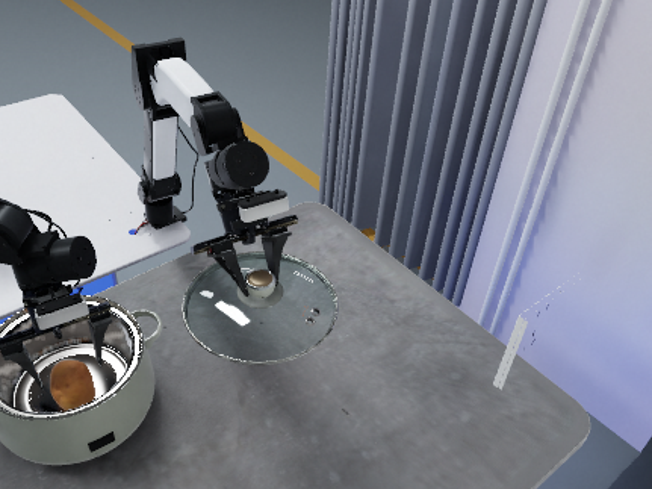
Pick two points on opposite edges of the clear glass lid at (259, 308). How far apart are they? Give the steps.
Actual size ≈ 23.5 cm
Edges: (181, 308), (338, 308)
Size in the image = 338 - 181 = 157 px
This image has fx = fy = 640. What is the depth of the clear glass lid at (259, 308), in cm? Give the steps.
Depth = focal length * actual size / size in the image = 640 * 23.5 / 157 = 95.8 cm
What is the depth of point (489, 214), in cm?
200.5
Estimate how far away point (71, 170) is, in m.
1.521
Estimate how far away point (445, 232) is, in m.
2.175
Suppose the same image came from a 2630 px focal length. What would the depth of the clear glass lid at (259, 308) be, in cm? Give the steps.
Depth = focal length * actual size / size in the image = 2630 * 23.5 / 157 = 393.7 cm
